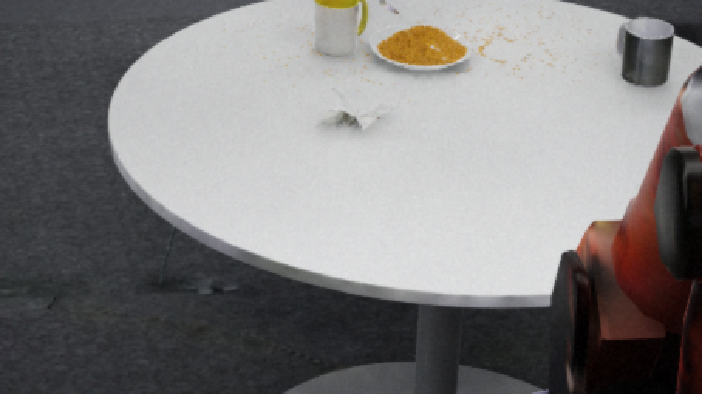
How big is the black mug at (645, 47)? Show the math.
Real size ≈ 13.4 cm
Edges: (645, 16), (645, 87)
Size in the image = 87 - 16 = 71 px
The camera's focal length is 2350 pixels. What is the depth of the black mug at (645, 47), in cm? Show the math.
Depth = focal length × real size / size in the image = 2350 × 13.4 / 71 = 443.5 cm
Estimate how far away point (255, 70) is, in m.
4.219
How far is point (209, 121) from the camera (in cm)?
402.5
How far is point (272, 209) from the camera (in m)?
3.757
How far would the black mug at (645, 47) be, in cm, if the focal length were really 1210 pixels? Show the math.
Depth = focal length × real size / size in the image = 1210 × 13.4 / 71 = 228.4 cm
